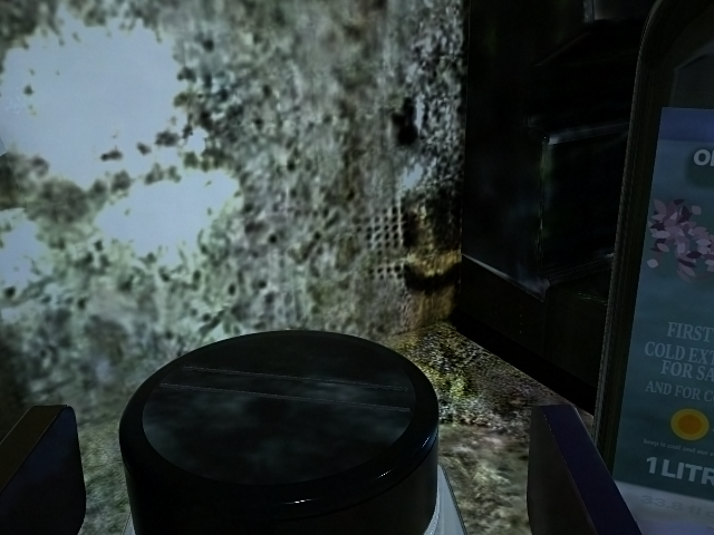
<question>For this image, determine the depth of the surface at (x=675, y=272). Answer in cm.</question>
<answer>Approx. 24.7 centimeters.</answer>
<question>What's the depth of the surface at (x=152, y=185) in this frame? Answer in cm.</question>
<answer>Approx. 38.8 centimeters.</answer>
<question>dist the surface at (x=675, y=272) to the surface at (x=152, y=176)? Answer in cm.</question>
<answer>Approx. 25.7 centimeters.</answer>
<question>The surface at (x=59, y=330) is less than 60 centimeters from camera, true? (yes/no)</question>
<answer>Yes.</answer>
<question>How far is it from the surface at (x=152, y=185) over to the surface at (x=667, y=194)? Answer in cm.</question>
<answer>Approx. 25.4 centimeters.</answer>
